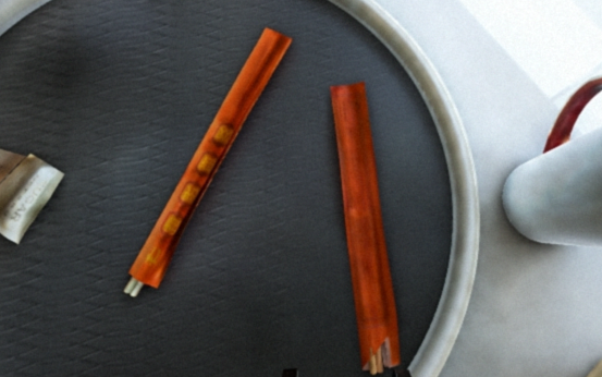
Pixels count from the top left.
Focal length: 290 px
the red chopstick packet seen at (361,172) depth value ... 224 mm
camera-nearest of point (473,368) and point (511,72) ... point (473,368)
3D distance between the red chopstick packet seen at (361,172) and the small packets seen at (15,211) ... 259 mm
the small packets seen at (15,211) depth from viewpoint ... 231 mm
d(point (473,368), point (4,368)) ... 354 mm
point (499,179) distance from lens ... 241 mm
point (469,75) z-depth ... 260 mm
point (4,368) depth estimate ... 221 mm
